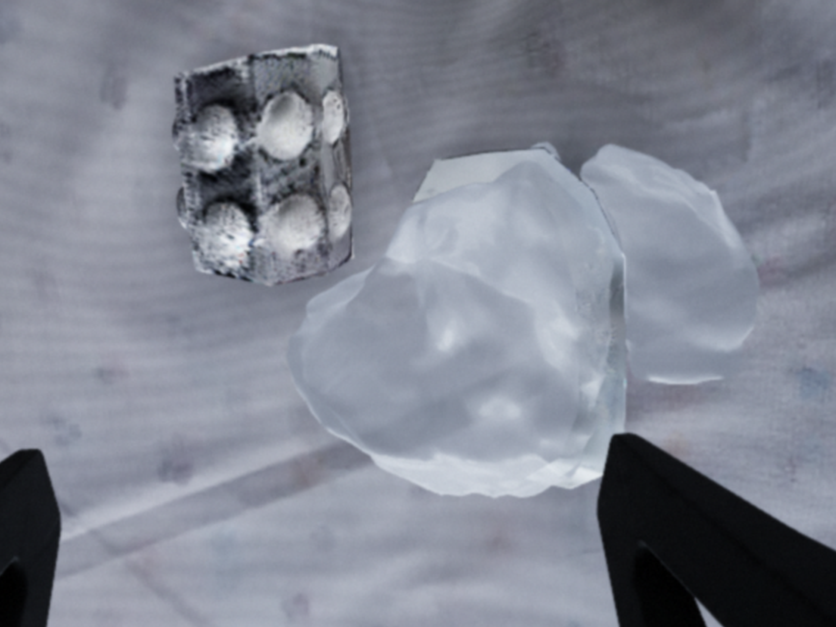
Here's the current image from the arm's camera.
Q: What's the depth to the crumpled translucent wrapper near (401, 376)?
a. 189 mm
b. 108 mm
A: a.
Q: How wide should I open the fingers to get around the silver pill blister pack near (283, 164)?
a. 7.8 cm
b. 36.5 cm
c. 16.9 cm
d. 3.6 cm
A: d.
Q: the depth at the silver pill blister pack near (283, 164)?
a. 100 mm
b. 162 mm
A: b.
